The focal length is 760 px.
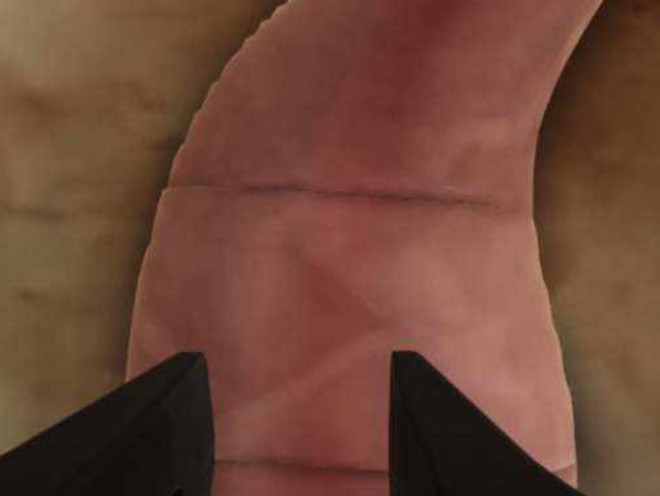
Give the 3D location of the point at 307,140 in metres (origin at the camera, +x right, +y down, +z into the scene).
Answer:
(-0.004, -0.018, 0.127)

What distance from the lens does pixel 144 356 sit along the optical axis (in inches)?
5.36

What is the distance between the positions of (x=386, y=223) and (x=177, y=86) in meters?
0.060

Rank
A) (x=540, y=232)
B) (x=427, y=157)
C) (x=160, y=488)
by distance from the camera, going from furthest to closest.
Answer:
1. (x=540, y=232)
2. (x=427, y=157)
3. (x=160, y=488)

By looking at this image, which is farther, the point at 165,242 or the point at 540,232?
the point at 540,232

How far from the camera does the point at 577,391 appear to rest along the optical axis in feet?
0.514

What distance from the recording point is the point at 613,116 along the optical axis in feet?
0.513

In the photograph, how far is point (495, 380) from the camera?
128mm

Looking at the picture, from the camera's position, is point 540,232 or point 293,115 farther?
point 540,232

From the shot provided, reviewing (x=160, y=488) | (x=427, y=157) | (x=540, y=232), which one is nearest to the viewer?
(x=160, y=488)

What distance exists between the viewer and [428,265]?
0.419ft

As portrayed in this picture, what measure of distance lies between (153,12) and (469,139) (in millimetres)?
75

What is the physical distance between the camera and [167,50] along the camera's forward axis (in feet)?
0.524

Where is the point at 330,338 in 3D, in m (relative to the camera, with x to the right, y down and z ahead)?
(0.000, 0.015, 0.128)

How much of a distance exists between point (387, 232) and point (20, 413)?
9.0 centimetres

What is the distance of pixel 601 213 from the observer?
0.513 feet

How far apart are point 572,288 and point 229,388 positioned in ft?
0.247

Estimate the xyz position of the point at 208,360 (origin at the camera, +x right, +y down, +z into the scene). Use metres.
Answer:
(-0.021, 0.019, 0.129)

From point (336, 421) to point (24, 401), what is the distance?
0.243 feet

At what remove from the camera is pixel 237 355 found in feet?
0.418

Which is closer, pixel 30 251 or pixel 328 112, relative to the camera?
pixel 328 112

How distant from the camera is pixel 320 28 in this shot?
13.1 cm
